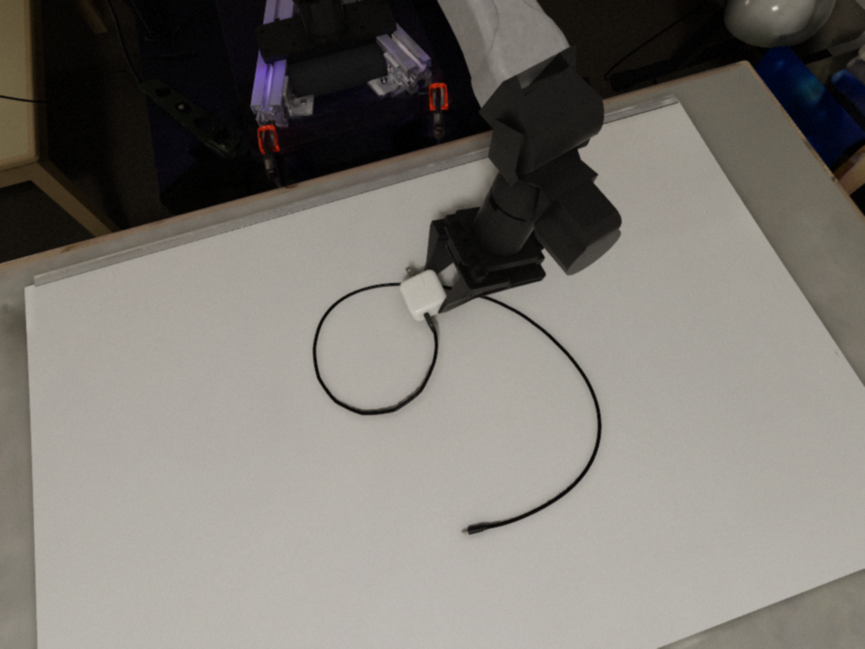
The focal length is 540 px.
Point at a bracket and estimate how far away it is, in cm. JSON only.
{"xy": [231, 142], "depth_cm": 77.6}
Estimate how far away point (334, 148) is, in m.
0.777
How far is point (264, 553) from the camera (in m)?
0.541
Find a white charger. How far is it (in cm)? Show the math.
Pixel: (422, 297)
Edges: (415, 275), (433, 315)
Apparent size = sqrt((433 - 415)^2 + (315 - 275)^2) = 44 px
True size: about 4.9 cm
Depth = focal length * true size / apparent size = 540 * 4.9 / 44 = 60.1 cm
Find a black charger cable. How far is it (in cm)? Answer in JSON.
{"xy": [470, 529], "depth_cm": 53.6}
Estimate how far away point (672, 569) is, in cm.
52.4
